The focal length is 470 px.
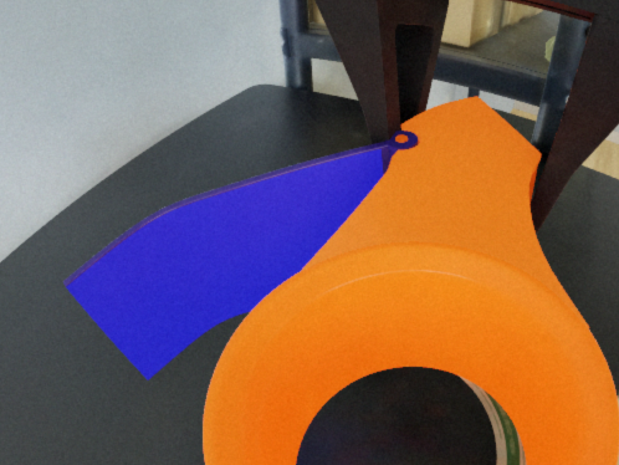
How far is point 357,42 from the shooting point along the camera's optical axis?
4.80 inches

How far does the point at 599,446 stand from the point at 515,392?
0.042 m

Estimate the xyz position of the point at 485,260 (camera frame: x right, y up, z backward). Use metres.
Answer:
(0.039, -0.005, -0.102)

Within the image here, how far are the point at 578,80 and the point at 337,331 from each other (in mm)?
86

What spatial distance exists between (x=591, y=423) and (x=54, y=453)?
0.223m

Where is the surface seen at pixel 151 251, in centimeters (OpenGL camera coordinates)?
(-4.9, -0.5, -14.0)

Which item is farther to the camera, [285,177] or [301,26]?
[301,26]

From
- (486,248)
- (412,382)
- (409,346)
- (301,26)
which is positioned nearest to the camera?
(486,248)

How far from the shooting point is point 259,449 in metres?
0.093

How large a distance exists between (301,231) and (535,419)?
0.300ft

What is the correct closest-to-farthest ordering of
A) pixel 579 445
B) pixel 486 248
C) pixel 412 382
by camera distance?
pixel 579 445
pixel 486 248
pixel 412 382

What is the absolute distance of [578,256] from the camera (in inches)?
10.59

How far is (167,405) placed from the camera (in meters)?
0.206

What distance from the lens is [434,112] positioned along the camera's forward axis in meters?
0.149

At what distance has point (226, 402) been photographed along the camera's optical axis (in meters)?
0.089

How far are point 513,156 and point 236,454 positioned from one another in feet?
0.352

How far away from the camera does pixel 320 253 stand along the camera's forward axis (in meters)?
0.112

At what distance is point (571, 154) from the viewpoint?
0.365ft

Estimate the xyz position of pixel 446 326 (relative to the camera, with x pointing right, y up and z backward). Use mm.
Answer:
(35, -24, -117)

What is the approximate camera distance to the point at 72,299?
26.8cm

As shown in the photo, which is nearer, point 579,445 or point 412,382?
point 579,445

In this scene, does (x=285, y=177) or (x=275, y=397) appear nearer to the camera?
(x=275, y=397)

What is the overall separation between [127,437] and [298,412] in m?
0.120
